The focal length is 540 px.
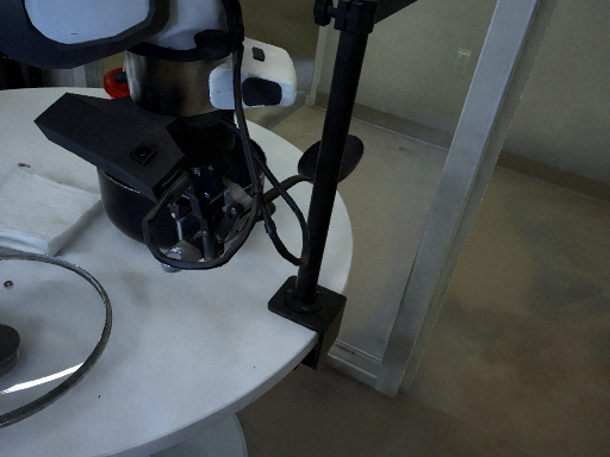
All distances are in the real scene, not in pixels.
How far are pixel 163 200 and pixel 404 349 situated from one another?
116.4cm

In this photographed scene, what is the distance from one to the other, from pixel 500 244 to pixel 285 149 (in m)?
1.435

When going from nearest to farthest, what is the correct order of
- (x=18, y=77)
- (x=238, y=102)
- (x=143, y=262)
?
(x=238, y=102)
(x=143, y=262)
(x=18, y=77)

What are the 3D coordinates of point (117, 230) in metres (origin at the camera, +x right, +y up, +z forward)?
(-0.277, -0.003, 0.791)

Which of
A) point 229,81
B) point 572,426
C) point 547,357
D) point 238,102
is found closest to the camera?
point 238,102

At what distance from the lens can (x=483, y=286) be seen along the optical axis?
1970mm

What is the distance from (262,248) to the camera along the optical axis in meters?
0.803

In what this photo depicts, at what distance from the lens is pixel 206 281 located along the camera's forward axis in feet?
2.386

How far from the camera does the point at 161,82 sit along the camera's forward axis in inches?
15.00

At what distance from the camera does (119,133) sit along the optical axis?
375 mm

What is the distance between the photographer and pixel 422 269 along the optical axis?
1257mm

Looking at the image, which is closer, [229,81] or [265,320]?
[229,81]

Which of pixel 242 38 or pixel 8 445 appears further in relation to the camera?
pixel 8 445

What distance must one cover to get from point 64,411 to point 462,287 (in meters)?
1.627

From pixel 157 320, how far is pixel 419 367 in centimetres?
113.3

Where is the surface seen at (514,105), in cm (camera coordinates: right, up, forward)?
(40.5, 23.9, 103.7)

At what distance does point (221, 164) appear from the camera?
17.76 inches

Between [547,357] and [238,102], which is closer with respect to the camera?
[238,102]

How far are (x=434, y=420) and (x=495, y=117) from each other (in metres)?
0.863

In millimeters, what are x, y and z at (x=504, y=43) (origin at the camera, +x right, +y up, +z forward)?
(354, 328, 949)

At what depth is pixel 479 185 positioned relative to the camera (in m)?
1.146

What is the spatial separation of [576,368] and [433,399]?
0.525 m

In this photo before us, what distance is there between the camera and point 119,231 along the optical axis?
0.789 meters
